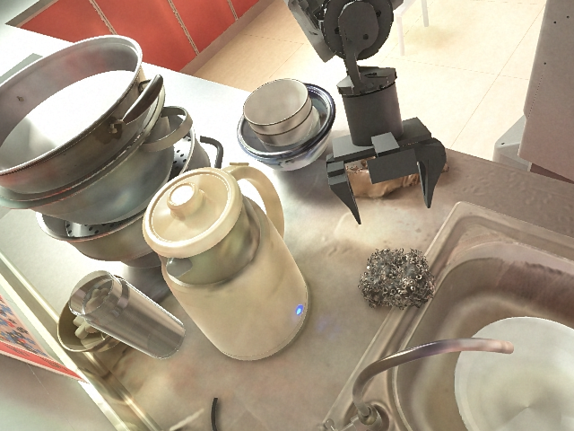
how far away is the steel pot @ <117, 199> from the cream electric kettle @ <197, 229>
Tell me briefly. About 215 millimeters, straight-line.
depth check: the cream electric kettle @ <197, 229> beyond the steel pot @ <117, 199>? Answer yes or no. no
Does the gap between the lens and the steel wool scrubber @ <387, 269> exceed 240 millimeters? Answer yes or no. yes
